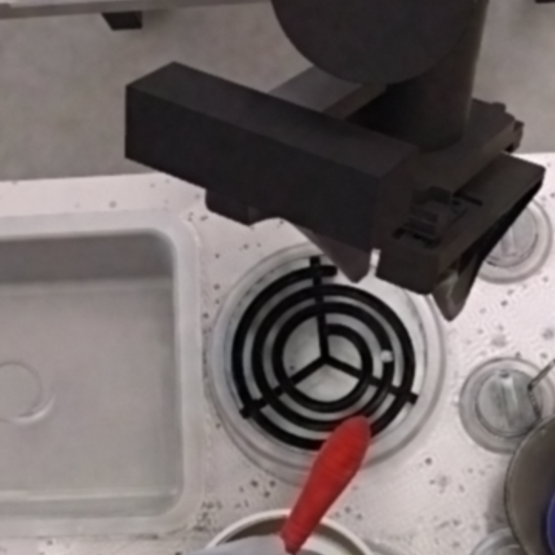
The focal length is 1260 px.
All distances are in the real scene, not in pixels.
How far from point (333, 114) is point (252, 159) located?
0.04m

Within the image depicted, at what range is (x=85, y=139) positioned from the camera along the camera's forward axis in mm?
1390

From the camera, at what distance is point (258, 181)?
0.38 metres

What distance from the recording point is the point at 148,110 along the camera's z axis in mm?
394

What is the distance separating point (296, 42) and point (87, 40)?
3.577ft

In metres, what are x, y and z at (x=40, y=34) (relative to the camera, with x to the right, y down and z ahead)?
(-0.261, -0.268, 1.416)

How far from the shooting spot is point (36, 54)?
1413 millimetres

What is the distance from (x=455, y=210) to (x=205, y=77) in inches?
4.04

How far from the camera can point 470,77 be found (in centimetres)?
44.0

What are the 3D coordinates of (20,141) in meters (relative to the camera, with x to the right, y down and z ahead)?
(-0.281, -0.149, 1.398)

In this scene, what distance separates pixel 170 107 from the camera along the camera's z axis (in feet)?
1.27

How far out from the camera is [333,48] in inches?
14.02

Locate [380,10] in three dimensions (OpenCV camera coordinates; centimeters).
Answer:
(2.8, -7.3, 34.7)

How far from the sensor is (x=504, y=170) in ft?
1.60

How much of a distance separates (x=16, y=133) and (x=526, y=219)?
829mm

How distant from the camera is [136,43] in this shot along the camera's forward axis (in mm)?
1402

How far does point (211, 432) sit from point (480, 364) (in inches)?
6.15
